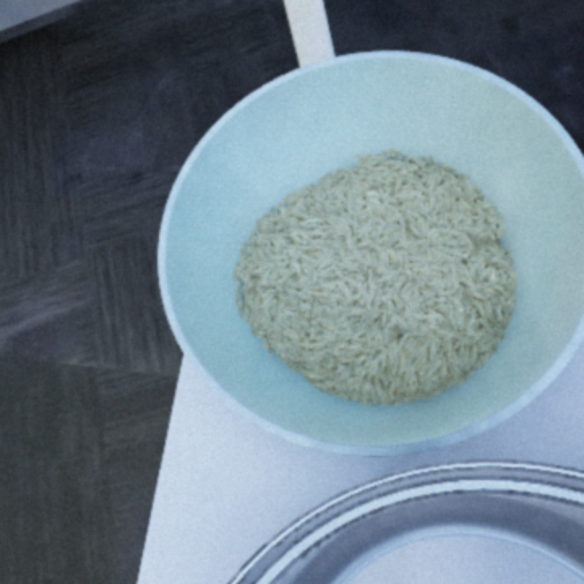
the light blue bowl at <414, 106> est. width	5.9 inches.
